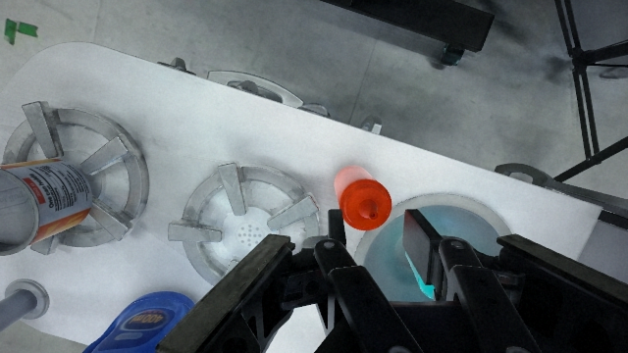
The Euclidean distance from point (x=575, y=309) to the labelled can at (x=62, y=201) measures 31.3 cm.
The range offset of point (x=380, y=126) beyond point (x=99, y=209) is 12.7 cm.
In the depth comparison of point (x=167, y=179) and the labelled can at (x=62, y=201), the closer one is the labelled can at (x=62, y=201).
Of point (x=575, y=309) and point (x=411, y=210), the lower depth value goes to point (x=575, y=309).
